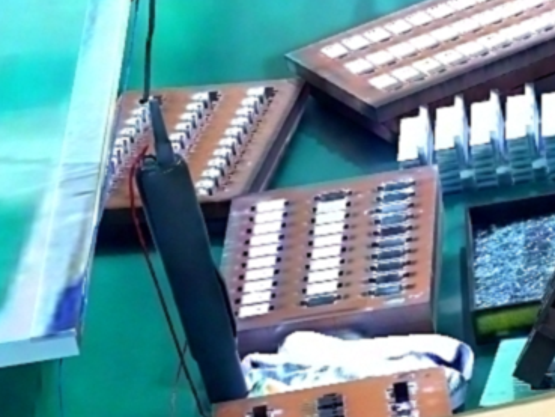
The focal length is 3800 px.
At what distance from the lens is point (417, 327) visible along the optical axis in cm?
314.2

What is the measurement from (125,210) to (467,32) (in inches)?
15.99

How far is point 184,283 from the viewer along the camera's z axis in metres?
3.011

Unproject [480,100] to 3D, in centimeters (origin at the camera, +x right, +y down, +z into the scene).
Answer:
(19.1, -10.2, 358.4)

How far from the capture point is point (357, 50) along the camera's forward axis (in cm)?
366.9

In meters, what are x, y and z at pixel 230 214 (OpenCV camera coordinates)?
(-0.041, 0.005, 3.375)

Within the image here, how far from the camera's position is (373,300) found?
3154mm

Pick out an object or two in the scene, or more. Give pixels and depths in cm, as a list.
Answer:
- black electric screwdriver (185, 219): 298.9 cm
- ribbed component (522, 161): 344.6 cm
- brown pad tray (373, 270): 321.8 cm

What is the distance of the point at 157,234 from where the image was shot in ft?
9.827

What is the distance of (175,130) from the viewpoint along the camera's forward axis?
11.876 ft

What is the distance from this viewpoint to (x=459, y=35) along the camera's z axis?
3.651 metres

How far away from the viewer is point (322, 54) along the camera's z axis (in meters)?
3.676

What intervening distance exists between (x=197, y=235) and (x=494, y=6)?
0.784 meters
